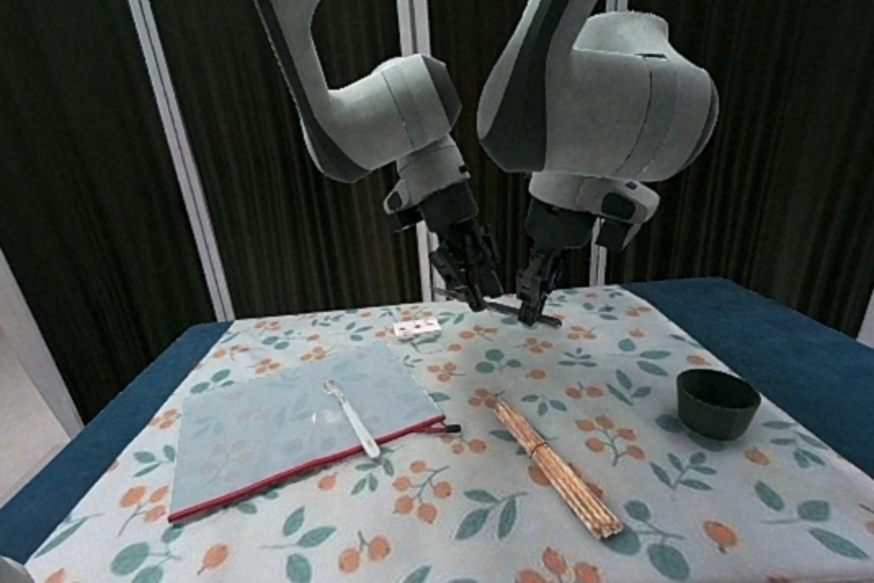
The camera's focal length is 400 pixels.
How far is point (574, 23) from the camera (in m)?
0.265
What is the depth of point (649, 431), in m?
0.483
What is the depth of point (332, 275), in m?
1.076
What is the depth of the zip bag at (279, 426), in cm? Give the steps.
Actual span ~ 33.8 cm
Endpoints: (175, 460), (419, 383)
Apparent span = sqrt((419 - 175)**2 + (460 - 383)**2) = 256 px
Distance = focal length * actual span / apparent span = 400 * 33.8 / 256 = 52.8 cm
